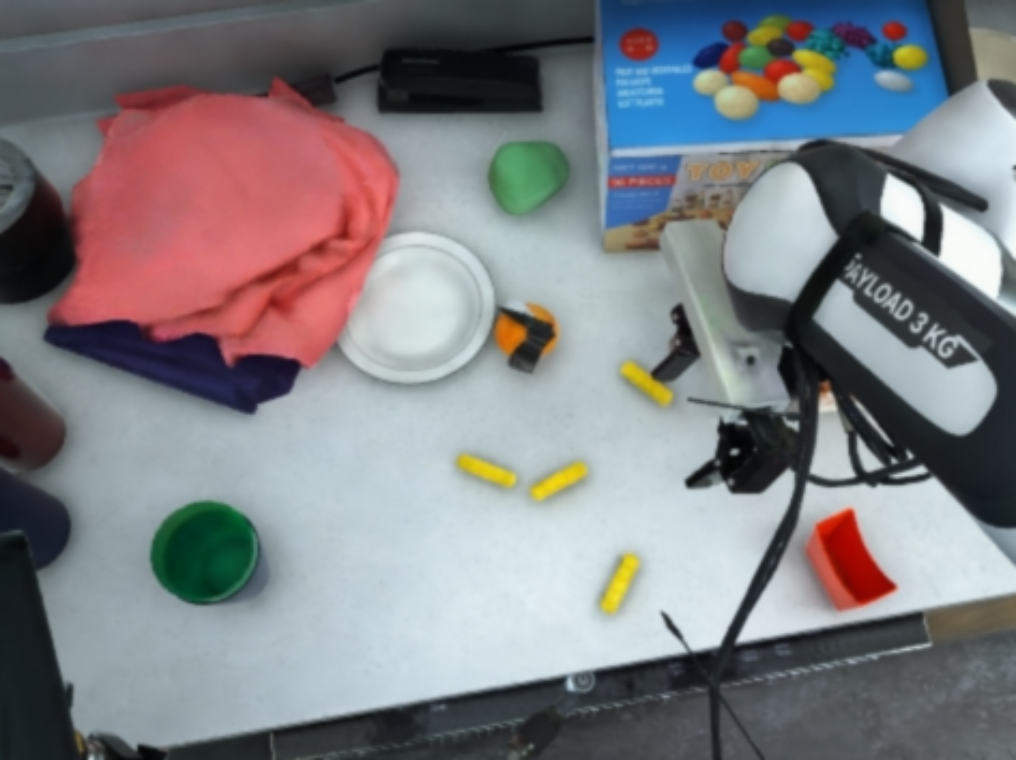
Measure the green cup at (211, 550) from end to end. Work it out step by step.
Physical span ~ 8.4 cm
Edges: (150, 550), (257, 550)
Span in pixels = 257 - 150 = 107 px
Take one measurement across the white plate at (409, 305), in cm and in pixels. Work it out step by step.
Physical span ~ 15.2 cm
Edges: (391, 384), (457, 241)
Span in pixels = sqrt((457 - 391)**2 + (384 - 241)**2) = 157 px
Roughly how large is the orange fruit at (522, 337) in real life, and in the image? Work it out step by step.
Physical span ~ 6.0 cm
Edges: (512, 368), (533, 305)
Span in pixels = sqrt((533 - 512)**2 + (368 - 305)**2) = 66 px
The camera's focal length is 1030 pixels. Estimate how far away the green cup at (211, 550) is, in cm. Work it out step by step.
Distance from the camera = focal length * physical span / span in pixels = 1030 * 8.4 / 107 = 80.9 cm
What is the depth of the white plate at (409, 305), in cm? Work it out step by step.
Distance from the camera = focal length * physical span / span in pixels = 1030 * 15.2 / 157 = 99.7 cm
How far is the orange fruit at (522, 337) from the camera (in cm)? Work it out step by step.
Distance from the camera = focal length * physical span / span in pixels = 1030 * 6.0 / 66 = 93.6 cm
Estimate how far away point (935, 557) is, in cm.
90.7
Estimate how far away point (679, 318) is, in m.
0.767
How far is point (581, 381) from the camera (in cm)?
95.5
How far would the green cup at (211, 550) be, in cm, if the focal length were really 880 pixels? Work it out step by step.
Distance from the camera = focal length * physical span / span in pixels = 880 * 8.4 / 107 = 69.1 cm
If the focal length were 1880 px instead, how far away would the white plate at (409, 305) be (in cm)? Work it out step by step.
Distance from the camera = focal length * physical span / span in pixels = 1880 * 15.2 / 157 = 182.0 cm
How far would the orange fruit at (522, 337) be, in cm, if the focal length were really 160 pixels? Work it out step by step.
Distance from the camera = focal length * physical span / span in pixels = 160 * 6.0 / 66 = 14.5 cm
